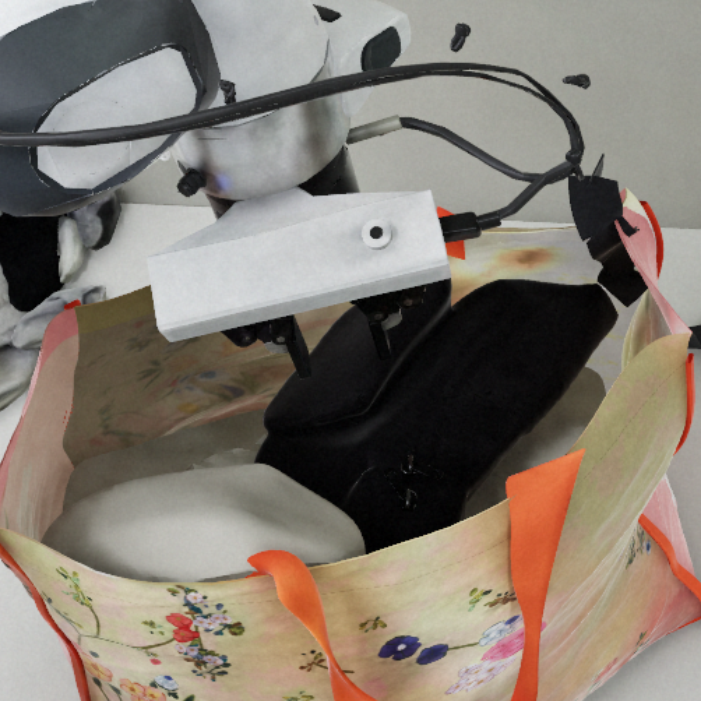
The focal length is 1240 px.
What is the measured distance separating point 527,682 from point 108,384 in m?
0.377

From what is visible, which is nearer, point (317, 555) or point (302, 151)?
point (302, 151)

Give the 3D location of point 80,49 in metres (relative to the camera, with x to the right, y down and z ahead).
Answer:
(-0.099, -0.110, 0.452)

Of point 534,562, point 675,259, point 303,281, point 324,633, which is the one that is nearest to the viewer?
point 303,281

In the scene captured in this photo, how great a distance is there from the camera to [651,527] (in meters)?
0.891

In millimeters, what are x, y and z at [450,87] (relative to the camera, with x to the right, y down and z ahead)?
(94, -248, 1167)

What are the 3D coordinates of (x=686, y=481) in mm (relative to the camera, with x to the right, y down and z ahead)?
(282, 110, 1037)

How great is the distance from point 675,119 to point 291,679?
0.672m

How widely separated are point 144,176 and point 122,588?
835mm

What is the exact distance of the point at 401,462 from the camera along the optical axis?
74.7cm

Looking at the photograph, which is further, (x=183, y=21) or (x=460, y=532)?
(x=460, y=532)

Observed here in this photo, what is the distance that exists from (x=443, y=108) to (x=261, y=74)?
68.7 centimetres

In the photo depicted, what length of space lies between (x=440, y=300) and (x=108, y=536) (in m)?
0.294

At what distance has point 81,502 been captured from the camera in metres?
0.708

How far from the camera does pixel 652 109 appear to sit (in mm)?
1119

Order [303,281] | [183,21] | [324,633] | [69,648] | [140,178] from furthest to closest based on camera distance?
1. [140,178]
2. [69,648]
3. [324,633]
4. [303,281]
5. [183,21]

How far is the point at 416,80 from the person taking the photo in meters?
1.172

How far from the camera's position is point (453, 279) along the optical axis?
3.209ft

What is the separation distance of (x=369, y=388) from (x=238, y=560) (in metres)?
0.208

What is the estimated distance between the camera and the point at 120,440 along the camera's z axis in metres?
0.954

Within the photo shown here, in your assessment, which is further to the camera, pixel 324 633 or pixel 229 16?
pixel 324 633

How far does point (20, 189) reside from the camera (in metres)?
0.474

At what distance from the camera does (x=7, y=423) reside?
1.254 meters
